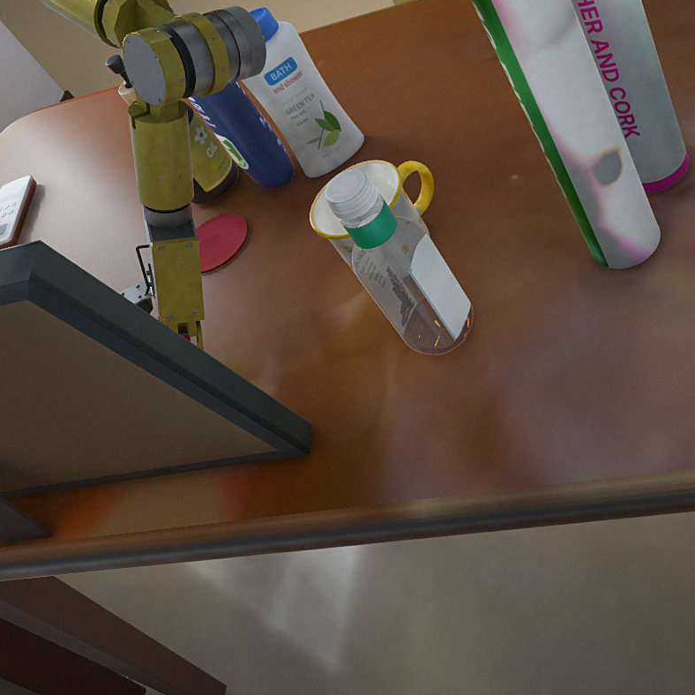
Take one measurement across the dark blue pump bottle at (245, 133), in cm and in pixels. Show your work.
Real size ≈ 6.0 cm
Opposite edges: (225, 149), (265, 119)
Apparent size = sqrt((265 - 225)^2 + (149 - 119)^2) = 50 px
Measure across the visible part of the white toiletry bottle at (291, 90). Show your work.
Real size ≈ 7.4 cm
Opposite edges: (264, 108), (319, 73)
Apparent size = sqrt((319 - 264)^2 + (108 - 73)^2) = 65 px
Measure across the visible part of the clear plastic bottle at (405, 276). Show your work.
Real size ≈ 7.2 cm
Opposite edges: (373, 299), (439, 253)
Apparent size = sqrt((439 - 373)^2 + (299 - 253)^2) = 80 px
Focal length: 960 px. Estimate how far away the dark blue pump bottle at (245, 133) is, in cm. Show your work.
Depth = focal length * real size / apparent size = 960 * 6.0 / 50 = 115.2 cm
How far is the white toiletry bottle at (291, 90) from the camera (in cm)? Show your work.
Depth = focal length * real size / apparent size = 960 * 7.4 / 65 = 109.3 cm
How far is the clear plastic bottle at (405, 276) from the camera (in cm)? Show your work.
Depth = focal length * real size / apparent size = 960 * 7.2 / 80 = 86.4 cm
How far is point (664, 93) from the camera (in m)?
0.880
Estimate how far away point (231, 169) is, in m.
1.212
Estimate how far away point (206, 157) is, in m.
1.174
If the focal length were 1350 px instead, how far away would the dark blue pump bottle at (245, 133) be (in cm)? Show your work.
Depth = focal length * real size / apparent size = 1350 * 6.0 / 50 = 162.0 cm
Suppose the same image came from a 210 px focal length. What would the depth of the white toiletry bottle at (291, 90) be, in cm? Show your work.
Depth = focal length * real size / apparent size = 210 * 7.4 / 65 = 23.9 cm
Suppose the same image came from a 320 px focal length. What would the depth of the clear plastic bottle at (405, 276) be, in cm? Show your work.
Depth = focal length * real size / apparent size = 320 * 7.2 / 80 = 28.8 cm
